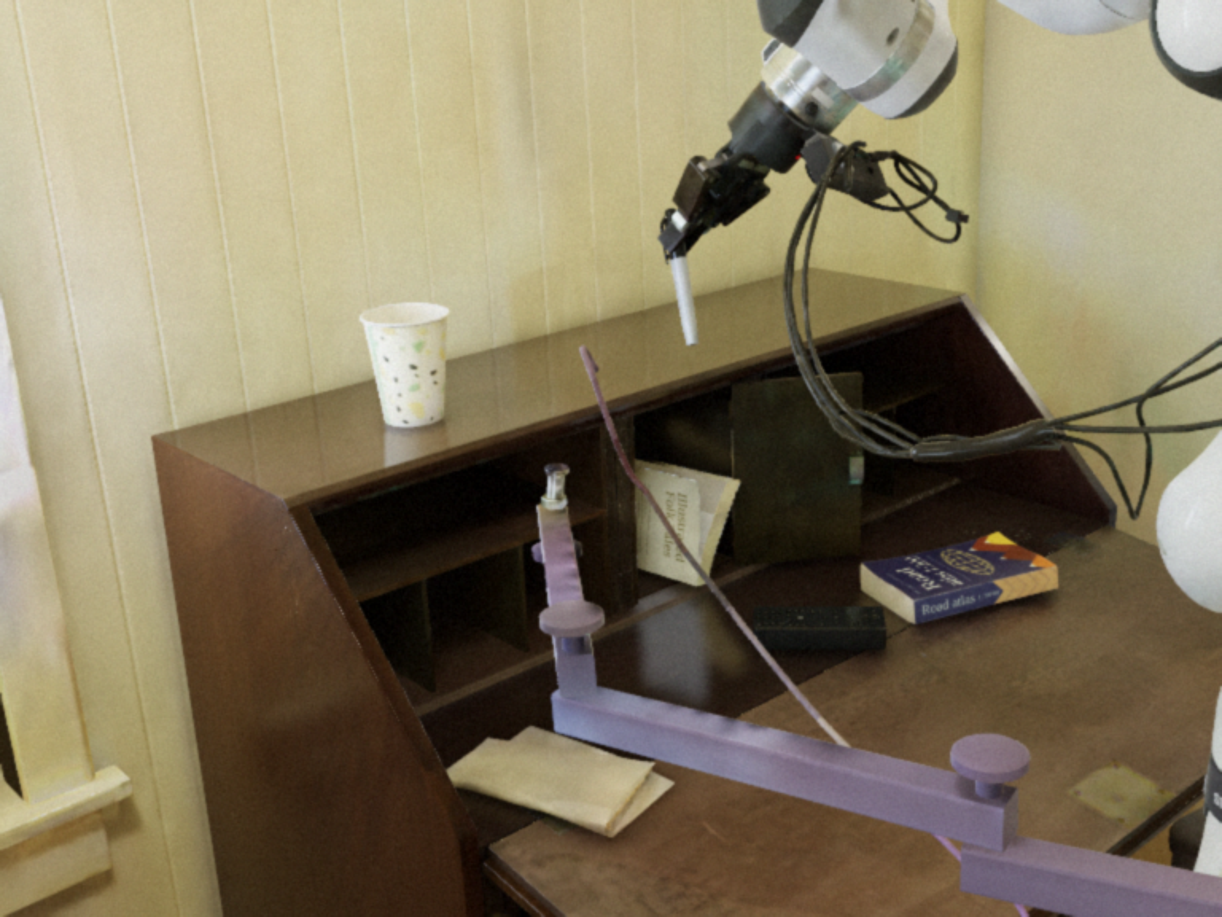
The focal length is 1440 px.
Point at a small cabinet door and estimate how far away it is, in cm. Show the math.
Position in the image: (793, 440)
Edge pixels: (795, 377), (797, 560)
Span in the image = sqrt((797 - 795)^2 + (560 - 377)^2) = 183 px
True span ≈ 22.4 cm
Distance = focal length * true span / span in the image = 1440 * 22.4 / 183 = 176.3 cm
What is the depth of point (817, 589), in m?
1.642
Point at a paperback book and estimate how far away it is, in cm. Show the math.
Position in the image: (914, 588)
Edge pixels: (872, 597), (1045, 558)
Span in the image = sqrt((1045 - 872)^2 + (597 - 558)^2) = 177 px
True span ≈ 20.3 cm
Distance = focal length * true span / span in the image = 1440 * 20.3 / 177 = 165.2 cm
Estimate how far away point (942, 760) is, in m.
1.334
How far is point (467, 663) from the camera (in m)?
1.499
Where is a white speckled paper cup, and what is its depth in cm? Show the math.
Position in the image: (419, 333)
Edge pixels: (404, 302), (404, 426)
Span in the image = 426 - 302 = 124 px
True span ≈ 13.2 cm
Distance = focal length * true span / span in the image = 1440 * 13.2 / 124 = 153.3 cm
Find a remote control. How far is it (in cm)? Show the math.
Position in the image: (844, 621)
Edge pixels: (753, 628), (886, 628)
Span in the image = 886 - 753 = 133 px
True span ≈ 13.7 cm
Distance = focal length * true span / span in the image = 1440 * 13.7 / 133 = 148.3 cm
